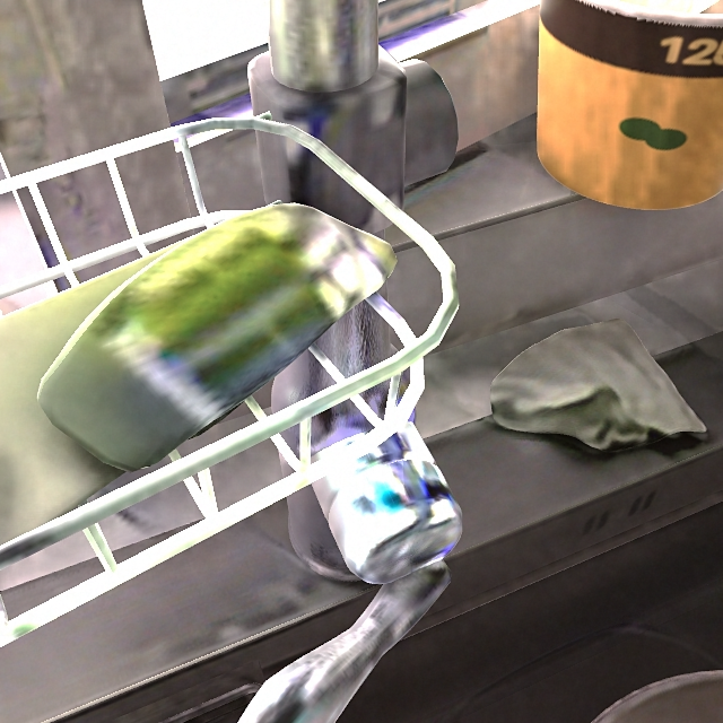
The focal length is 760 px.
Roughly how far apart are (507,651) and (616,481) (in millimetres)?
159

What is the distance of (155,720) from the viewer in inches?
12.76

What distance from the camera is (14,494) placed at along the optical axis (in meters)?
0.137

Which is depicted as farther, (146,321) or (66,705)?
(66,705)

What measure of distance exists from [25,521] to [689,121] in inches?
12.89

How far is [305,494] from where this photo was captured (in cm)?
30.3

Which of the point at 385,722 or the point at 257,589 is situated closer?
the point at 257,589

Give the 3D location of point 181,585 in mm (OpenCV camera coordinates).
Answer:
(-81, 101, 343)

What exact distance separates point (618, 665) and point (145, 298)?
482 mm

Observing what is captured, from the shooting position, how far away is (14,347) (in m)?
0.159

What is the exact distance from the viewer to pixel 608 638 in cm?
53.2

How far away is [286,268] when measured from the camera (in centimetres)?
16.6

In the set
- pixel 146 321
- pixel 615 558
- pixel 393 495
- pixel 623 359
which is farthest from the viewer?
pixel 615 558

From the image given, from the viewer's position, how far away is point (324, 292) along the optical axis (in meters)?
0.167

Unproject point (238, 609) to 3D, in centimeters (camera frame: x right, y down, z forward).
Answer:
(-5.4, 10.9, 33.5)

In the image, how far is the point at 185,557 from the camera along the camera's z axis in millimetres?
353

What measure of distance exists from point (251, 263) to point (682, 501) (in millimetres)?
341
